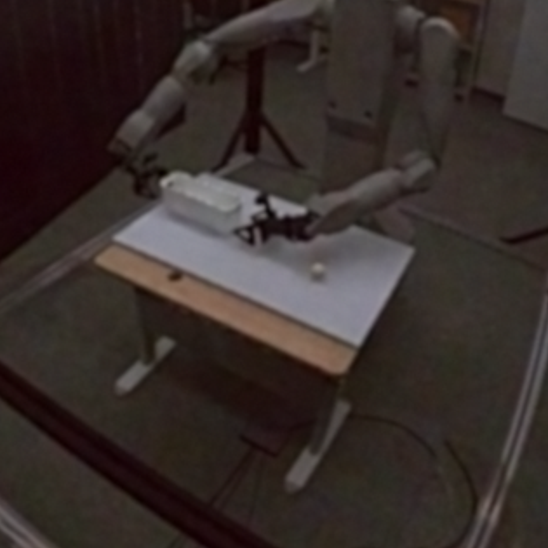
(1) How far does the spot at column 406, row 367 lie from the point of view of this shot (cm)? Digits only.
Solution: 218
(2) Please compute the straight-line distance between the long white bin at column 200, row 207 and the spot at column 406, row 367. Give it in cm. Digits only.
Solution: 107
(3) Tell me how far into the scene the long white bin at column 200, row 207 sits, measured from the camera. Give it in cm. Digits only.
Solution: 169
